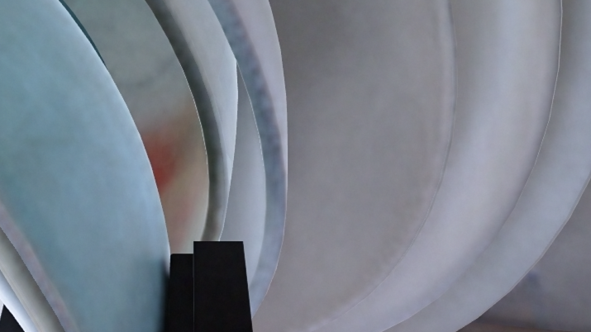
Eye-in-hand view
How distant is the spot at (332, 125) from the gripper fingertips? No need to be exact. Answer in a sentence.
I estimate 8cm.
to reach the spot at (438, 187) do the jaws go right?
yes
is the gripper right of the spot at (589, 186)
no
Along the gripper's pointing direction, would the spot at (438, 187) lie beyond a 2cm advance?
yes
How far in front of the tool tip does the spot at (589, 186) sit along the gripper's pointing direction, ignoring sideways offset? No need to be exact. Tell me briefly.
7cm from the fingertips.
